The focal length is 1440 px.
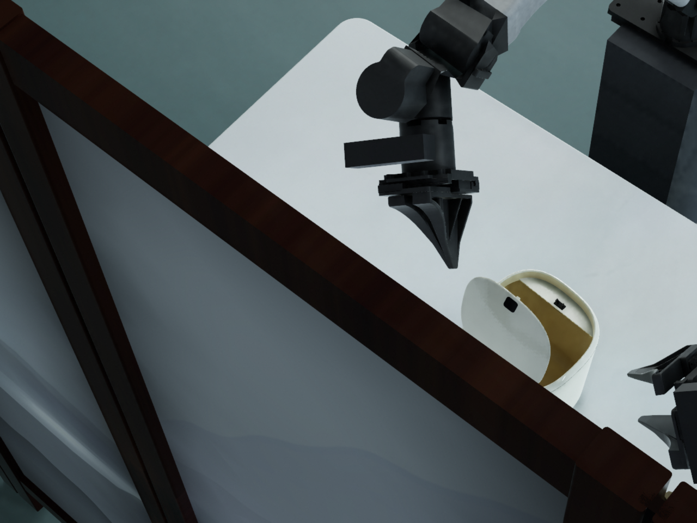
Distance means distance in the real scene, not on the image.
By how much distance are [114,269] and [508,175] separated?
2.845 feet

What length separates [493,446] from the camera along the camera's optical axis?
78.0 cm

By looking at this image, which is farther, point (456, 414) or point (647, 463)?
point (456, 414)

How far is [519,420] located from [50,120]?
0.390m

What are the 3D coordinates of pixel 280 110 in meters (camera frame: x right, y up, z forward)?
(-0.090, 0.200, 1.908)

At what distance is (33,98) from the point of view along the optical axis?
907 mm

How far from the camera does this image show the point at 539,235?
178.7 centimetres

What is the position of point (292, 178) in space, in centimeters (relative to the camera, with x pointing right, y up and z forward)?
(-7.2, 10.6, 185.0)

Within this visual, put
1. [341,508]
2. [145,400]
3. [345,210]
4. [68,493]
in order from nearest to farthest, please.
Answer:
[341,508]
[145,400]
[345,210]
[68,493]

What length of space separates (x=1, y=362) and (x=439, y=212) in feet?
1.868

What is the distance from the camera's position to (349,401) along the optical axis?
89.7 centimetres

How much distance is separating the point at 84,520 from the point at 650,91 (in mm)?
1045

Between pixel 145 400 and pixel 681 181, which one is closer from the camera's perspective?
pixel 145 400

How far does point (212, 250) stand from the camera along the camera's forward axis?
877mm

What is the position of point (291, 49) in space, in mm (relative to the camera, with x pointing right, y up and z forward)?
(-116, 427, 2892)

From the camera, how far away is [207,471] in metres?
1.328

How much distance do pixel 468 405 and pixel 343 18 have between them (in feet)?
7.443

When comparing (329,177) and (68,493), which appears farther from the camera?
(68,493)

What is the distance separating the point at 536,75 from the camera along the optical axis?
111.28 inches

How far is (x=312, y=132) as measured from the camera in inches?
74.31

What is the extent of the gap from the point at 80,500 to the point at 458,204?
2.715 feet

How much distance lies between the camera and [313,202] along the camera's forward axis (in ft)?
6.003

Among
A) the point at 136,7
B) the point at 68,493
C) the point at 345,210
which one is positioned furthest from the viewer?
the point at 136,7
